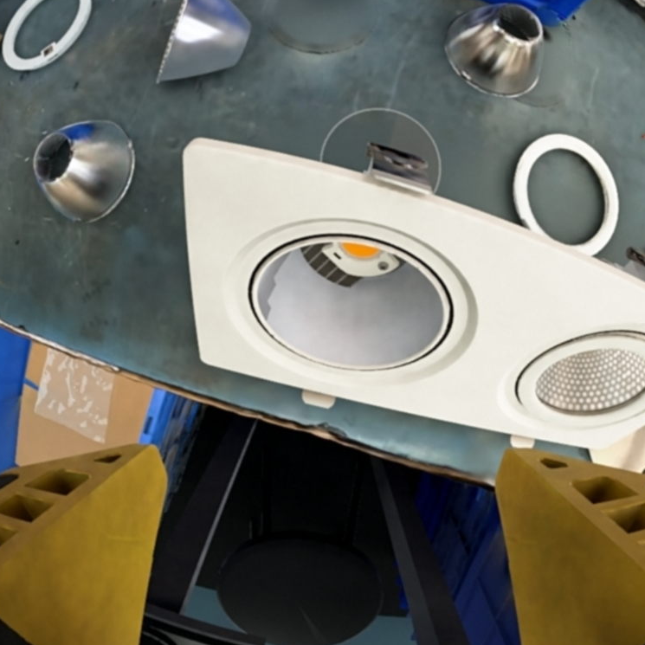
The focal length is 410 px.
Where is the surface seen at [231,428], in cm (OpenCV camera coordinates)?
(-17.7, 20.1, 76.6)

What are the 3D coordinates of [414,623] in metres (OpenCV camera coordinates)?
(0.111, 0.382, 0.417)

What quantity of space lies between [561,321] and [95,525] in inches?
6.97

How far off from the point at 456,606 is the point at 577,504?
0.82 m

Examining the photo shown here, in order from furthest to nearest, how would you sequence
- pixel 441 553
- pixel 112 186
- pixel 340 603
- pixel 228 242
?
pixel 441 553, pixel 340 603, pixel 112 186, pixel 228 242

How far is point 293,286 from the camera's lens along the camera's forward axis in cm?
22.3

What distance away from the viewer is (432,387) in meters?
0.21

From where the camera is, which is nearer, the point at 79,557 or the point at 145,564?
the point at 79,557

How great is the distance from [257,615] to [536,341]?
0.82m

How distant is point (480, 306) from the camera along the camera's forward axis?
160 millimetres

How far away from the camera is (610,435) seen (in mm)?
228

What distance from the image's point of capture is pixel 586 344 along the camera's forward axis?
16.6 centimetres

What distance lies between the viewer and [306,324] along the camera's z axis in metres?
0.23

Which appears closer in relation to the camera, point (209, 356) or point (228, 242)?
point (228, 242)

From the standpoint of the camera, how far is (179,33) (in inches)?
7.04

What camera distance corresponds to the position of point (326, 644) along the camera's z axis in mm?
701

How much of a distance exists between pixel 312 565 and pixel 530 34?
0.81 meters
